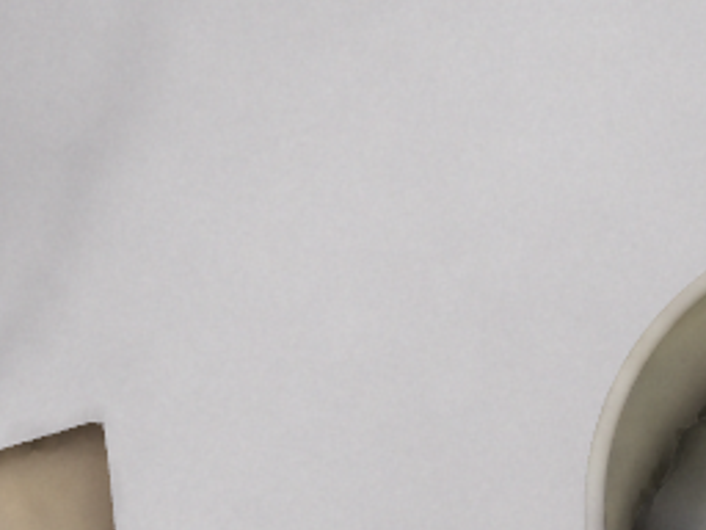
What depth would a depth sensor at the camera report for pixel 475,42 in centimeters? Return JSON.
Answer:
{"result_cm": 39.0}
Pixel 663,277 from pixel 108,349, distance in centimeters? Return JSON.
Answer:
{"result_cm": 11.5}
What's the depth to pixel 376,523 in centimeters? Return JSON.
Answer:
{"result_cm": 36.1}
What is the depth value of pixel 108,349 in centimeters? Return JSON.
Answer:
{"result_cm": 39.0}
